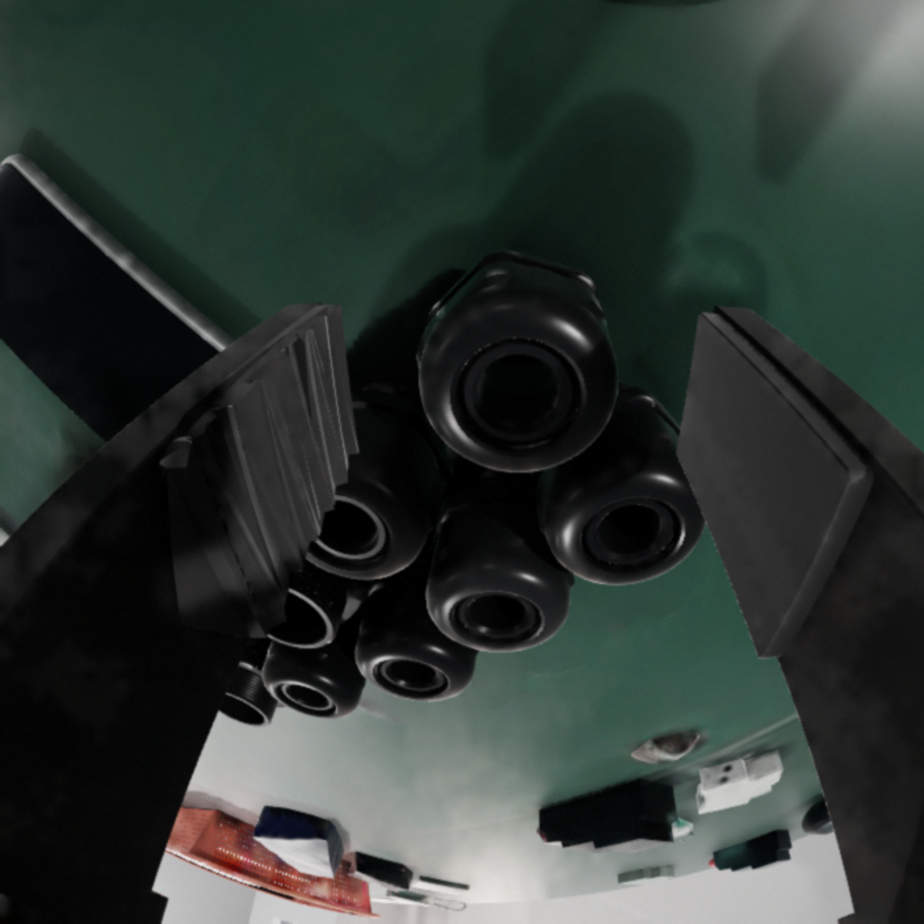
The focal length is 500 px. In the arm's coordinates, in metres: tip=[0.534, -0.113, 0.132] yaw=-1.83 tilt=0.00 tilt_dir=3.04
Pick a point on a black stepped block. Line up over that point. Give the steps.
Black stepped block: at (607, 824)
Spot straight below the gripper: (519, 296)
Error right in the image ≈ 0.070 m
Error up in the image ≈ -0.357 m
Image right, in the arm's axes = (cos(yaw), sin(yaw)) = (cos(-1.83), sin(-1.83)) = (-0.256, -0.967)
Image up, in the arm's axes = (-sin(yaw), cos(yaw)) = (0.967, -0.256)
Move = error right × image right + error up × image up = 0.070 × (-0.256, -0.967) + (-0.357) × (0.967, -0.256) = (-0.363, 0.024) m
Target = tip + move = (0.534, -0.113) + (-0.363, 0.024) = (0.171, -0.089) m
Distance to move = √((-0.363)² + 0.024²) = 0.364 m
Already lined up (within 0.02 m)? 0.364 ≥ 0.02, so no
